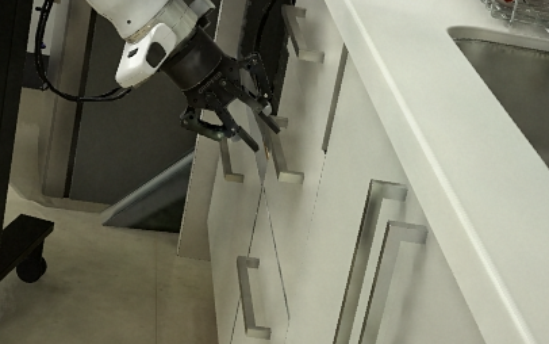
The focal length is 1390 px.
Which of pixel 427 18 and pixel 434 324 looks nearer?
pixel 434 324

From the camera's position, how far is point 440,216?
0.97m

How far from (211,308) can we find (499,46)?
4.396 ft

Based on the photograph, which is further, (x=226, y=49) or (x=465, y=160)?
(x=226, y=49)

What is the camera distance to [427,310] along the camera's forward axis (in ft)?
3.54

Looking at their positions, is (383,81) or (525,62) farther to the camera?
(525,62)

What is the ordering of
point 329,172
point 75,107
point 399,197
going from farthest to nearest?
point 75,107 → point 329,172 → point 399,197

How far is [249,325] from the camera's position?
1834mm

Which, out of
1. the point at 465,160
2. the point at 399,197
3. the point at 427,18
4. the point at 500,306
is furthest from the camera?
the point at 427,18

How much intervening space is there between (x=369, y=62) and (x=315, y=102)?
1.352 ft

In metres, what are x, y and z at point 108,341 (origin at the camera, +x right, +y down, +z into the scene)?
(-0.296, 0.304, 2.501)

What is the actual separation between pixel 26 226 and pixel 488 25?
4.433ft

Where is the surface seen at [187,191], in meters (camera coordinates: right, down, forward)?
(-0.181, 0.041, 2.899)

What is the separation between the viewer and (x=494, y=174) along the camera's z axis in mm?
1017

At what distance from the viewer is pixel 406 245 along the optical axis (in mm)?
1190

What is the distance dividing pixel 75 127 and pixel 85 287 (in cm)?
46.8

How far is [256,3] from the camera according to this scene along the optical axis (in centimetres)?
249.2

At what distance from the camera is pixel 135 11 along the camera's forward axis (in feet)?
5.61

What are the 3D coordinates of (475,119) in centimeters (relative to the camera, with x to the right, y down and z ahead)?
(16.6, -4.3, 114.3)

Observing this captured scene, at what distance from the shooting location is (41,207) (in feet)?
9.89

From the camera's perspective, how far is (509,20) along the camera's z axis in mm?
1527

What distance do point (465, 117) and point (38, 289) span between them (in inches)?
64.58

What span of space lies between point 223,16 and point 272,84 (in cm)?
52.4
